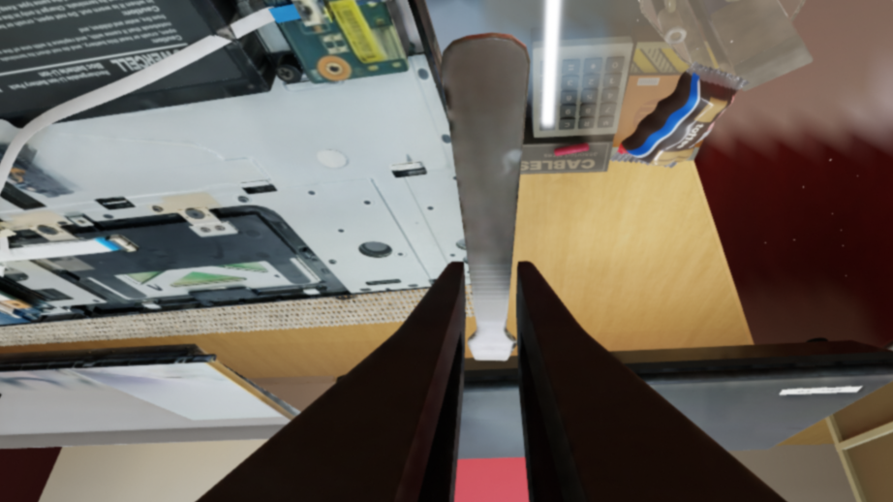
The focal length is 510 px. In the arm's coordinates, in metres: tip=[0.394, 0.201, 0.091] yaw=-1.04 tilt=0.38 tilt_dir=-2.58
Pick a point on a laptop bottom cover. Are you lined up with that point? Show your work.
Laptop bottom cover: at (214, 407)
Spot straight below the gripper: (487, 73)
Offset right in the image ~ -0.241 m
Offset up in the image ~ -0.370 m
Image right, in the arm's axes = (cos(yaw), sin(yaw)) = (cos(-1.04), sin(-1.04)) = (0.506, -0.862)
Image up, in the arm's axes = (-sin(yaw), cos(yaw)) = (0.862, 0.506)
Move = offset right * image right + offset up * image up = -0.241 * (0.506, -0.862) + (-0.370) * (0.862, 0.506) = (-0.441, 0.021) m
Target = tip + move = (0.394, 0.201) + (-0.441, 0.021) = (-0.047, 0.222) m
Distance to move = sqrt((-0.441)**2 + 0.021**2) = 0.441 m
Lined up (within 0.02 m)? 0.441 >= 0.02, so no
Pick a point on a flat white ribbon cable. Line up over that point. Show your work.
Flat white ribbon cable: at (193, 49)
Spot straight below the gripper: (487, 73)
Offset right in the image ~ -0.069 m
Offset up in the image ~ 0.027 m
Image right, in the arm's axes = (cos(yaw), sin(yaw)) = (cos(-1.04), sin(-1.04)) = (0.506, -0.862)
Image up, in the arm's axes = (-sin(yaw), cos(yaw)) = (0.862, 0.506)
Move = offset right * image right + offset up * image up = -0.069 * (0.506, -0.862) + 0.027 * (0.862, 0.506) = (-0.012, 0.073) m
Target = tip + move = (0.394, 0.201) + (-0.012, 0.073) = (0.382, 0.274) m
Distance to move = sqrt((-0.012)**2 + 0.073**2) = 0.074 m
Lined up before the move (within 0.02 m)? 0.074 >= 0.02, so no
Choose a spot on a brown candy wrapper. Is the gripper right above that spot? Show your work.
Brown candy wrapper: at (702, 93)
Spot straight below the gripper: (487, 73)
Offset right in the image ~ 0.064 m
Offset up in the image ~ 0.000 m
Image right, in the arm's axes = (cos(yaw), sin(yaw)) = (cos(-1.04), sin(-1.04)) = (0.506, -0.862)
Image up, in the arm's axes = (-sin(yaw), cos(yaw)) = (0.862, 0.506)
Move = offset right * image right + offset up * image up = 0.064 * (0.506, -0.862) + 0.000 * (0.862, 0.506) = (0.032, -0.055) m
Target = tip + move = (0.394, 0.201) + (0.032, -0.055) = (0.426, 0.146) m
Distance to move = sqrt(0.032**2 + (-0.055)**2) = 0.064 m
Lined up (within 0.02 m)? 0.064 >= 0.02, so no
